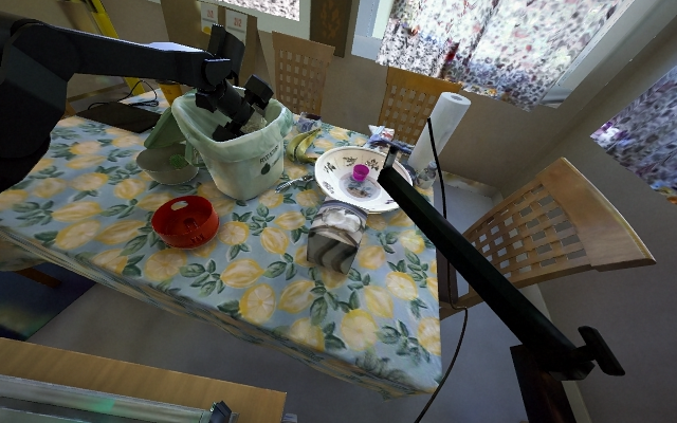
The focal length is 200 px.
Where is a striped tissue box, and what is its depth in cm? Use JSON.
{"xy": [343, 252], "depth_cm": 43.7}
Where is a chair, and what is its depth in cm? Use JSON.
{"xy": [591, 216], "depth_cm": 57.2}
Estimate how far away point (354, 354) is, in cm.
40.2
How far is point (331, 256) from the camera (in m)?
0.462
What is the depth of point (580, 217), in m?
0.595
